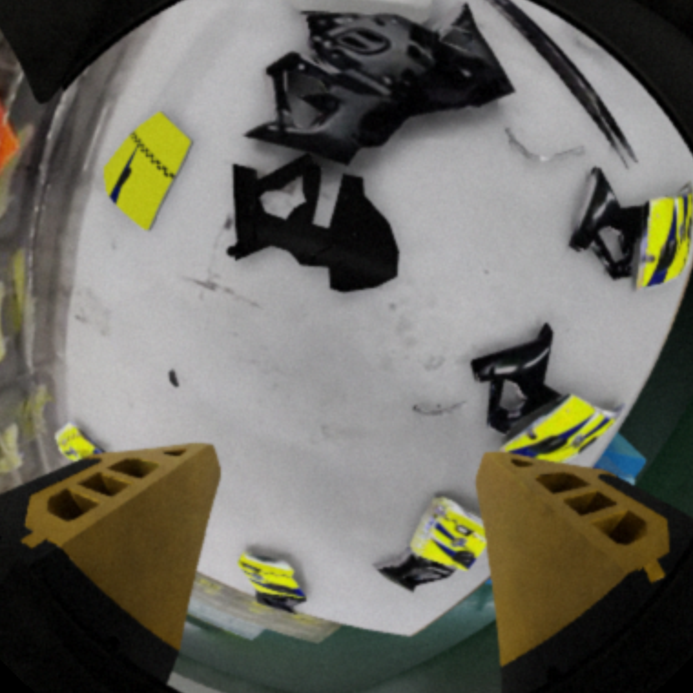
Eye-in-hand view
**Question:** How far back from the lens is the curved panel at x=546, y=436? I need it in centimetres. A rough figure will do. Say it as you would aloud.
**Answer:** fourteen centimetres

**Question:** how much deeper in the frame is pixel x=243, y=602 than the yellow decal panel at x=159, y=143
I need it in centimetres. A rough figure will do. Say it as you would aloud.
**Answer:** thirty-three centimetres

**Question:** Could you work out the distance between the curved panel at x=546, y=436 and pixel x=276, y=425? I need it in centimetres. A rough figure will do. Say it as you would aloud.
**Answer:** thirteen centimetres

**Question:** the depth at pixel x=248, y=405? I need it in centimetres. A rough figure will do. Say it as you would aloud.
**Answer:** sixteen centimetres

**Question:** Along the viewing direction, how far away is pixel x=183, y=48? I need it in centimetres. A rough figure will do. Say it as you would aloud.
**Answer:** eleven centimetres

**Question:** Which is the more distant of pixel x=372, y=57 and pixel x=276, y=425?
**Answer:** pixel x=276, y=425

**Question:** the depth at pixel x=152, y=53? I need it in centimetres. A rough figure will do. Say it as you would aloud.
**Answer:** eleven centimetres

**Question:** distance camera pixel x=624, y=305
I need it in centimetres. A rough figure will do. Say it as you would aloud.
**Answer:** thirteen centimetres

